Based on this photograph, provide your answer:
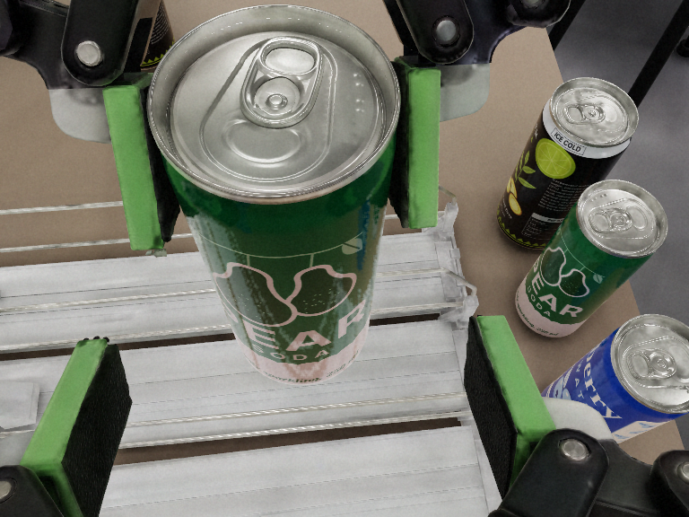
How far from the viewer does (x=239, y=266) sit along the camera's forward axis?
0.139 meters

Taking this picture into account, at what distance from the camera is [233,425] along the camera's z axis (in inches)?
15.90

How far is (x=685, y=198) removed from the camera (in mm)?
1598

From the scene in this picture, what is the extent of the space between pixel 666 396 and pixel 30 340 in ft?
1.319

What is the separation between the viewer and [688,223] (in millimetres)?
1564

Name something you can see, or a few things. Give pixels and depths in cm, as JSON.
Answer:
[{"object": "black can", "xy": [556, 175], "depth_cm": 39.2}, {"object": "green can", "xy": [293, 177], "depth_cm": 11.8}]

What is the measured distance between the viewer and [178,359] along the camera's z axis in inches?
16.68

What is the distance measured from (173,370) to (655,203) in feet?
1.066

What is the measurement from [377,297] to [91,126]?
13.14 inches

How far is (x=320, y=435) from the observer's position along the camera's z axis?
0.411 m

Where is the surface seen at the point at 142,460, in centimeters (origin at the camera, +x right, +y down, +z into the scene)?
(-13.4, 13.4, 40.1)

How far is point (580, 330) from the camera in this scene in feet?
1.480

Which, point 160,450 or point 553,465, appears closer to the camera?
point 553,465

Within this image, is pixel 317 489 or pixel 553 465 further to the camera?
pixel 317 489

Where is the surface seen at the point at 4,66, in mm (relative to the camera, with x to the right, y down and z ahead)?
(-312, -176, 555)

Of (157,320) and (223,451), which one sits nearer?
(223,451)

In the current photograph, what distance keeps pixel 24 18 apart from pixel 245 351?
127 millimetres

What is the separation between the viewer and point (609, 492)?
4.14 inches
